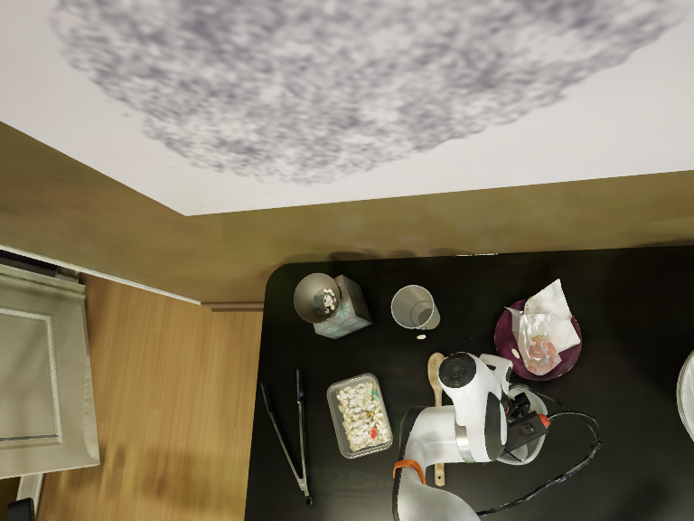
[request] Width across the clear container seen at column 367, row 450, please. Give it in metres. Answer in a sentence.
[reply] The estimated width of the clear container seen at column 367, row 450 is 0.14 meters.
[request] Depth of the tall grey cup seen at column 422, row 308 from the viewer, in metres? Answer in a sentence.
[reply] The tall grey cup seen at column 422, row 308 is at a depth of 1.34 meters.
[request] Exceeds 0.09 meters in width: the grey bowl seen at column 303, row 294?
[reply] yes
